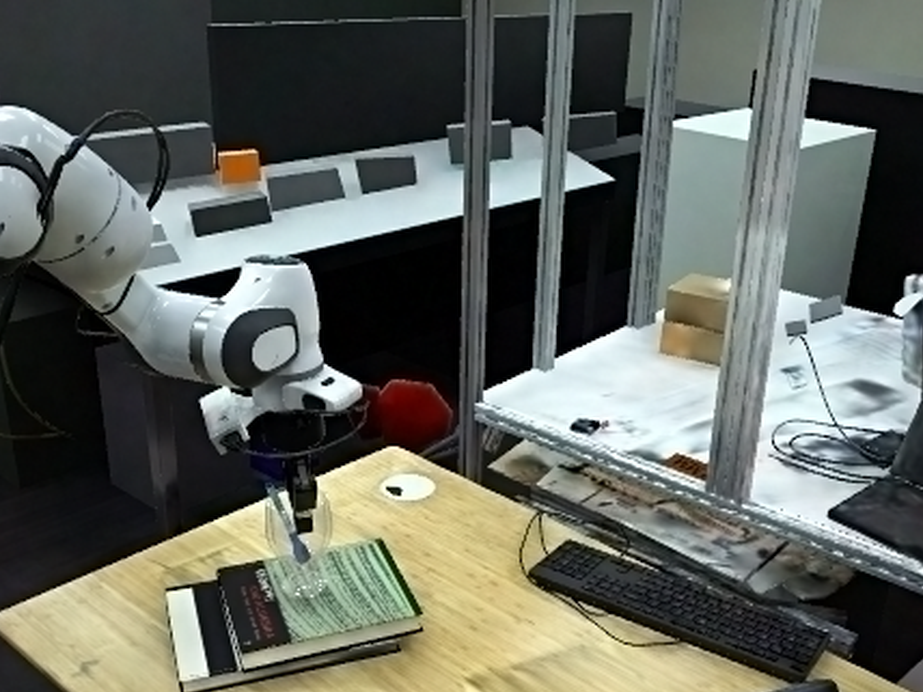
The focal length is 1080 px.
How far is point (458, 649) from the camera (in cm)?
147.7
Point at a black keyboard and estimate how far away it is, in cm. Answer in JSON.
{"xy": [568, 576], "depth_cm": 162.0}
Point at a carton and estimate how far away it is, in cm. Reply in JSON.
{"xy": [699, 337], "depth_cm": 249.5}
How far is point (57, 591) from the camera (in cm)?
154.9
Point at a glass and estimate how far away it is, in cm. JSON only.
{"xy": [300, 563], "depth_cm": 141.0}
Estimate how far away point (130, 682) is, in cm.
138.3
